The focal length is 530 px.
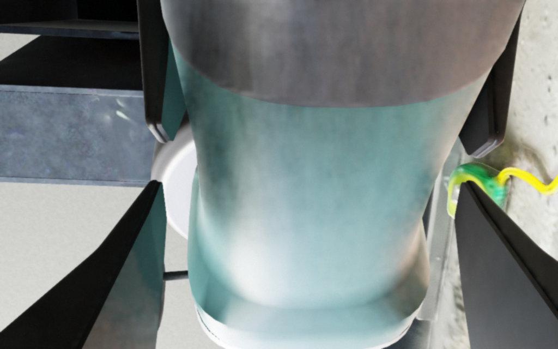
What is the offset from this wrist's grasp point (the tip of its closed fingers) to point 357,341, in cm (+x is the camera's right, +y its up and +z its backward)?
(1.3, -3.7, -0.7)

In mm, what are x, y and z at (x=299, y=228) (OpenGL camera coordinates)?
(4, -10, -102)

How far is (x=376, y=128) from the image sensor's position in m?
0.079

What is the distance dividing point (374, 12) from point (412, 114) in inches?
0.82

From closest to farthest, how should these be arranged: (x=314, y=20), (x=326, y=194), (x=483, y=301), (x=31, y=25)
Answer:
1. (x=314, y=20)
2. (x=326, y=194)
3. (x=483, y=301)
4. (x=31, y=25)

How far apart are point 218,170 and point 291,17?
41 millimetres

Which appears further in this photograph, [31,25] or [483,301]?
[31,25]

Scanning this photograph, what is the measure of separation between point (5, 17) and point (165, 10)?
123.1cm

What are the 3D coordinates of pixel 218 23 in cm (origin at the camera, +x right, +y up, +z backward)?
(-0.8, 1.9, -6.7)

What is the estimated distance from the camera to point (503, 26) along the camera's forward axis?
0.233 ft

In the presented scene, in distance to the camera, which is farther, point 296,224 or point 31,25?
point 31,25

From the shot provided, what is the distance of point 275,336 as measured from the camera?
0.443 ft

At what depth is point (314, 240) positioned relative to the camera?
0.106 meters

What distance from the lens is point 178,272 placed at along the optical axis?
1596 millimetres

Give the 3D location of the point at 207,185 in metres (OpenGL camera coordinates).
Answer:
(-0.015, -0.002, -0.111)

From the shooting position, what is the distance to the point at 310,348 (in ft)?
0.462

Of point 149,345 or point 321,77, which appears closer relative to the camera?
point 321,77

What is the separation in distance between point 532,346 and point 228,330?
72 millimetres

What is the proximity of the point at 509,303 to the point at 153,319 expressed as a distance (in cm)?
7.6

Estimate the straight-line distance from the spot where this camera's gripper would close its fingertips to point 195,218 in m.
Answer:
0.035

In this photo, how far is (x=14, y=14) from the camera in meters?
1.168

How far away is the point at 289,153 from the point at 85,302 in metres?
0.043

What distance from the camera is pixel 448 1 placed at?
6.2 cm

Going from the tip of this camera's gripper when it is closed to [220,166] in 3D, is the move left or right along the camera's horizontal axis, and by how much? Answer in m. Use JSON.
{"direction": "left", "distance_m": 0.018}

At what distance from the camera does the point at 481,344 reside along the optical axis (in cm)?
11.7

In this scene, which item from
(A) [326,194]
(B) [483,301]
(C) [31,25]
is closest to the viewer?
(A) [326,194]

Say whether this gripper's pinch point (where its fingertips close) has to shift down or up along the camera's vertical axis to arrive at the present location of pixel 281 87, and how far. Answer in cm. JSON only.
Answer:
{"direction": "up", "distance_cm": 1.8}
